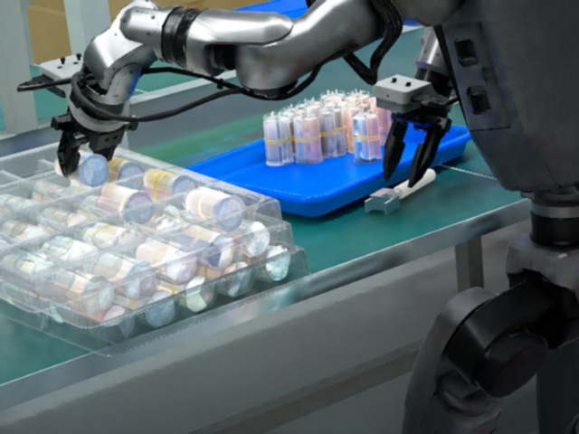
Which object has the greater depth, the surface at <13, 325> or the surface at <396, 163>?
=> the surface at <396, 163>
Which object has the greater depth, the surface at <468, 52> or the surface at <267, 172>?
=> the surface at <267, 172>
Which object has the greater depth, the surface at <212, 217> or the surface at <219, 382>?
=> the surface at <219, 382>
